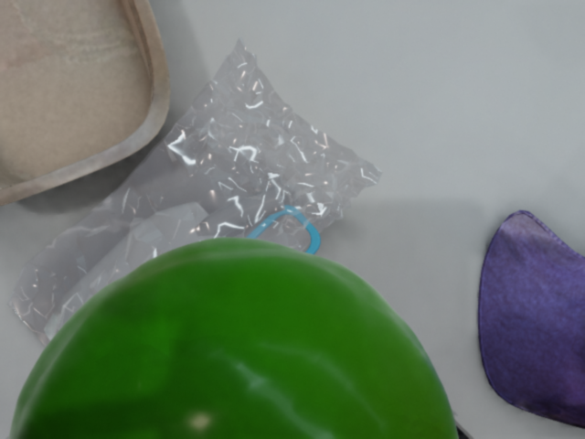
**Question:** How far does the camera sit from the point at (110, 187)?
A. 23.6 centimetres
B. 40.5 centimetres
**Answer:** A

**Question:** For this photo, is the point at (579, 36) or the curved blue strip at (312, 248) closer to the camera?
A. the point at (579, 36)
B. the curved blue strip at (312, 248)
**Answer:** B

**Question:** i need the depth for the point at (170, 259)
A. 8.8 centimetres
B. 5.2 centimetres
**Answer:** A

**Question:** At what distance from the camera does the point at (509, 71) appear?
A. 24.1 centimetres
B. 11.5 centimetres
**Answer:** A

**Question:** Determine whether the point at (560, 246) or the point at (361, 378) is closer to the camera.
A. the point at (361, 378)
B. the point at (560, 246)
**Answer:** A

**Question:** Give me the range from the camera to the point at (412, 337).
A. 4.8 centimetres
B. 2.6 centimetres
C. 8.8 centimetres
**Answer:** C

